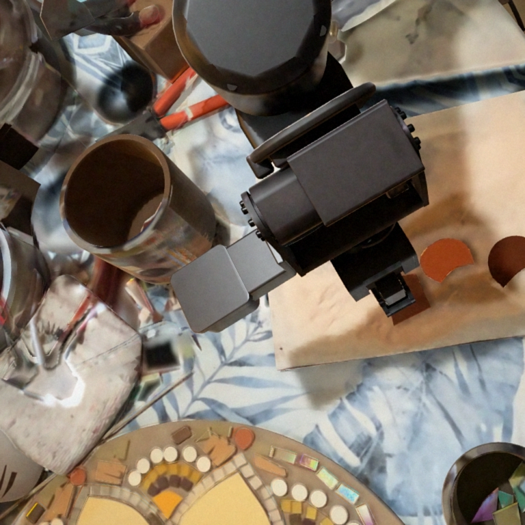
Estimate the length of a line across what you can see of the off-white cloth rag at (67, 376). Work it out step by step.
Actual span: about 16.1 cm
Edge pixels: (20, 451), (111, 309)
Span in the image = sqrt((111 - 20)^2 + (451 - 309)^2) = 169 px
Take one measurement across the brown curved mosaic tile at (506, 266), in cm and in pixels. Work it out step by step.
Actual span: about 4.3 cm
Edge pixels: (506, 237), (506, 285)
Span in the image = 285 - 237 = 48 px
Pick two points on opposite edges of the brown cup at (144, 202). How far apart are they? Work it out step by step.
Actual span: about 10.9 cm
Edge pixels: (93, 254), (179, 168)
Span in the image = sqrt((179 - 93)^2 + (254 - 168)^2) = 122 px
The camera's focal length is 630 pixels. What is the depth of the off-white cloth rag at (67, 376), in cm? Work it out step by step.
Distance from the camera = focal length * actual span / span in the image = 630 * 16.1 / 169 = 60.0 cm
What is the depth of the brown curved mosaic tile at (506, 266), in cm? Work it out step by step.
Distance from the camera = focal length * actual span / span in the image = 630 * 4.3 / 48 = 56.4 cm
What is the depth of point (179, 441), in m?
0.60
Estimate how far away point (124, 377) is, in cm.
62.5
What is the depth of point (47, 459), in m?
0.61
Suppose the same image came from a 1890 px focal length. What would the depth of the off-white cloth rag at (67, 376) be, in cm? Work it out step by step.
Distance from the camera = focal length * actual span / span in the image = 1890 * 16.1 / 169 = 180.1 cm
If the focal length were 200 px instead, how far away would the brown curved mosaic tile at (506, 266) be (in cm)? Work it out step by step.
Distance from the camera = focal length * actual span / span in the image = 200 * 4.3 / 48 = 17.9 cm
